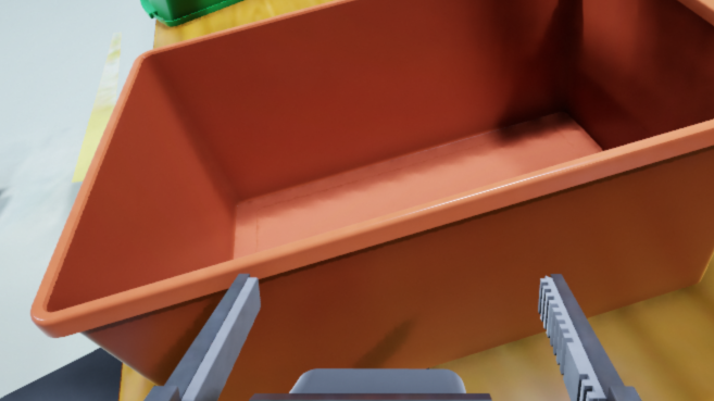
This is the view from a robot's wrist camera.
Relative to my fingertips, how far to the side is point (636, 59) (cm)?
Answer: 14.7 cm right to line up with point (636, 59).
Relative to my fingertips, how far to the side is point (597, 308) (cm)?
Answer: 10.4 cm right to line up with point (597, 308).
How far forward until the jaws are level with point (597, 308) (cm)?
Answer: About 10.0 cm, forward only.
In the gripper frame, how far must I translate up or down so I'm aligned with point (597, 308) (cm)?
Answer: It's 7.4 cm down in the gripper's frame.
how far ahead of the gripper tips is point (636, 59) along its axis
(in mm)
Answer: 194 mm or so.
